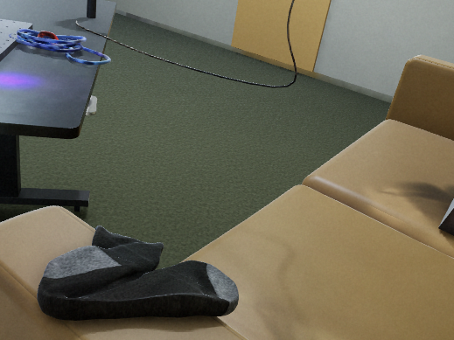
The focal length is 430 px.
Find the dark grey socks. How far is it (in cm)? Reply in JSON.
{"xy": [108, 282], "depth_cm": 35.5}
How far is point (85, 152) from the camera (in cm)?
202.2
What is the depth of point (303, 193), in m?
1.079
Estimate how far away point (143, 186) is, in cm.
184.1
